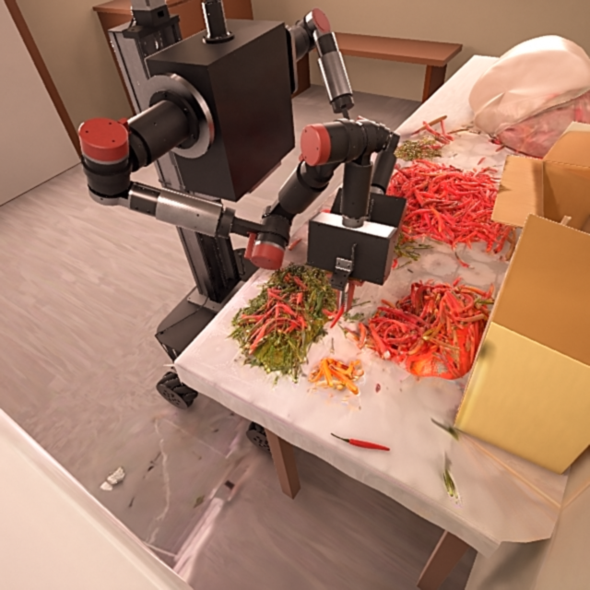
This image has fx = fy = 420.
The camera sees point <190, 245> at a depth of 1405 millimetres.
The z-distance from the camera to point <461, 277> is 961 millimetres.
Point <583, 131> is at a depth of 936 millimetres.
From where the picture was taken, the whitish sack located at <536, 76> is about 1297 millimetres away.
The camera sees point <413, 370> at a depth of 793 millimetres.
